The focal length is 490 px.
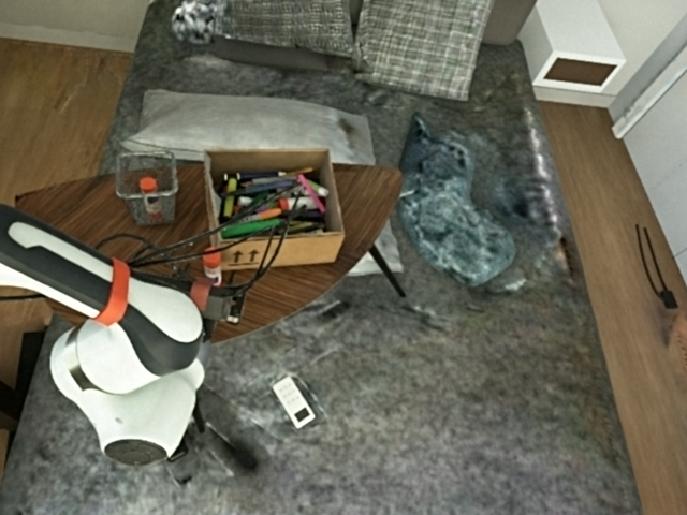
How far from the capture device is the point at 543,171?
1.950 m

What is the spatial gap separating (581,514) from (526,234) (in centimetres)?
87.8

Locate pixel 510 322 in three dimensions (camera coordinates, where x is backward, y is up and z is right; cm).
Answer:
(-157.0, -20.4, 52.2)

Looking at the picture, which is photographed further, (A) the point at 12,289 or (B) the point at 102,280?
(A) the point at 12,289

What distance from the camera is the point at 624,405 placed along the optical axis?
2.080 meters

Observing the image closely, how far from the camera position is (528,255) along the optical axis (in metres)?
1.719

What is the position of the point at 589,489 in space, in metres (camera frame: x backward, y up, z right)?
(-1.355, -0.626, 0.662)

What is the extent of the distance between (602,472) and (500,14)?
1761 mm

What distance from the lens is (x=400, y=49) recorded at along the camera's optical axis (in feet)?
6.254

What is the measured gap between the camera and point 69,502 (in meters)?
1.104

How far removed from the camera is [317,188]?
0.949 metres

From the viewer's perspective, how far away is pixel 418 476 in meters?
1.281

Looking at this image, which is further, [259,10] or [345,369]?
[259,10]

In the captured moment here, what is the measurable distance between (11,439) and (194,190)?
3.858ft

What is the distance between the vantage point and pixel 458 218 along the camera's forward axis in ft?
5.313

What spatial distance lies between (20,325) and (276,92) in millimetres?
1279
